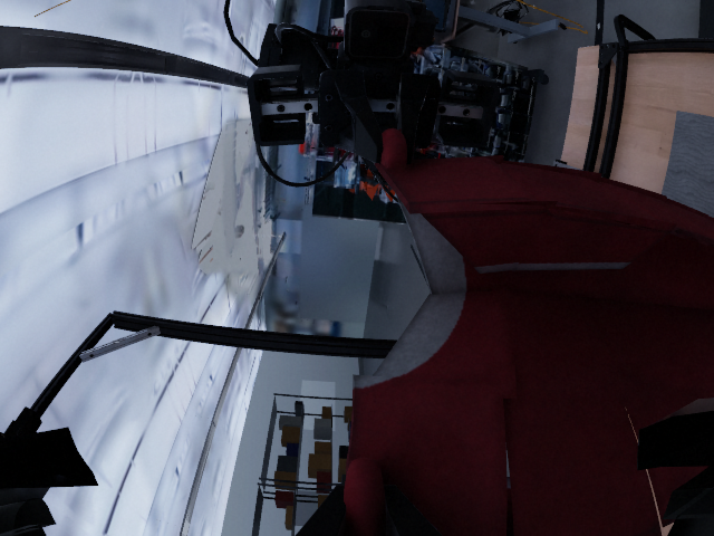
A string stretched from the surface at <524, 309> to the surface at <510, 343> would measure 3 cm.
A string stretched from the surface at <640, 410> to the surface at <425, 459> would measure 12 cm.
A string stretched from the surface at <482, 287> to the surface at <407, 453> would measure 13 cm.
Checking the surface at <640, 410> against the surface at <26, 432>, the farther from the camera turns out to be the surface at <26, 432>.
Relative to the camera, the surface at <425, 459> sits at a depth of 11 cm.
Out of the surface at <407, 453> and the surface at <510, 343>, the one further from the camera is the surface at <510, 343>.
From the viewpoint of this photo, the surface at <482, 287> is 21 cm away.
